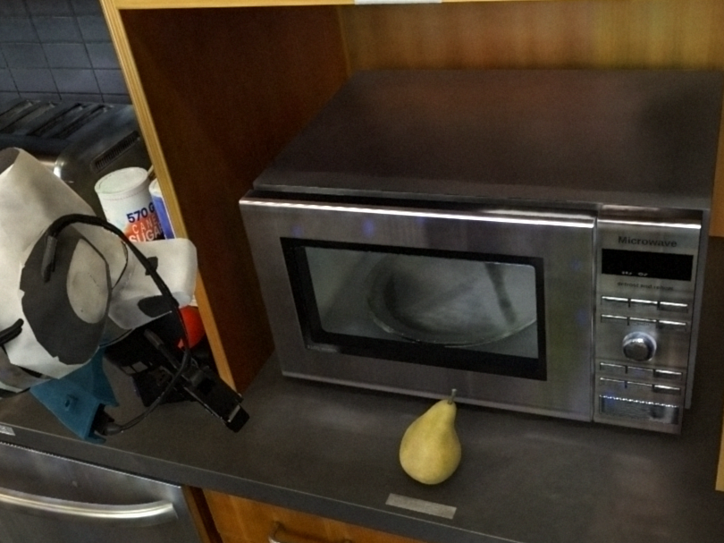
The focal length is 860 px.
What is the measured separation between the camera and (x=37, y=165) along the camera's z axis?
2.125 feet

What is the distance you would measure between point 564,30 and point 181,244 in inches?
26.48

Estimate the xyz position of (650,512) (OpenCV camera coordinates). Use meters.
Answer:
(0.290, 0.242, 0.871)

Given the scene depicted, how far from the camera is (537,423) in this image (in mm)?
994

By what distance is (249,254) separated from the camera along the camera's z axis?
109.2 centimetres

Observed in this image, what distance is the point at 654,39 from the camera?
1.126m

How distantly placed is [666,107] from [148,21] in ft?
1.896

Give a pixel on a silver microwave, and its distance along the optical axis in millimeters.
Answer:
[576, 209], 846 millimeters

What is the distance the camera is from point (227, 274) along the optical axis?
1.048 m

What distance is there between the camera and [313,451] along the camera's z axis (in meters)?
1.007

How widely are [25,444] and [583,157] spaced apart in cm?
79.8

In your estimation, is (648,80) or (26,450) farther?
(26,450)

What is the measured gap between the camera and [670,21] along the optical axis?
110.5cm

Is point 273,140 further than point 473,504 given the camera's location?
Yes

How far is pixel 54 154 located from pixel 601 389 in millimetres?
887

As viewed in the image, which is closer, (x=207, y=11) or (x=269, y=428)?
(x=207, y=11)

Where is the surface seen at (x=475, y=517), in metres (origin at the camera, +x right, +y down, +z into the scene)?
(0.118, 0.256, 0.895)

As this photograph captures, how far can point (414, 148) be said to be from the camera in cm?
99.7
